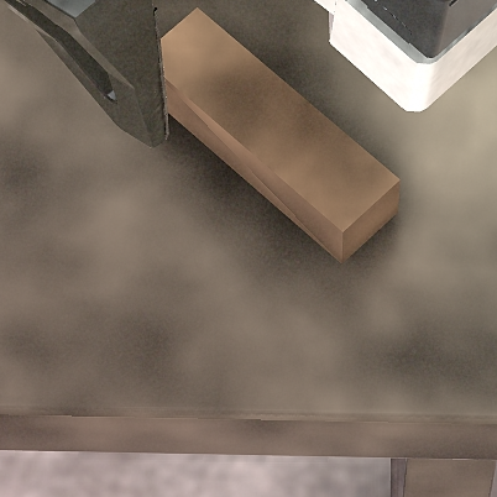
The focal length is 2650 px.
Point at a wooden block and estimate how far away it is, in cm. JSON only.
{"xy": [282, 146], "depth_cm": 64.5}
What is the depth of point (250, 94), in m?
0.652
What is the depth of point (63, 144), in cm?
66.6
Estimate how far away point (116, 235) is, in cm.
65.4
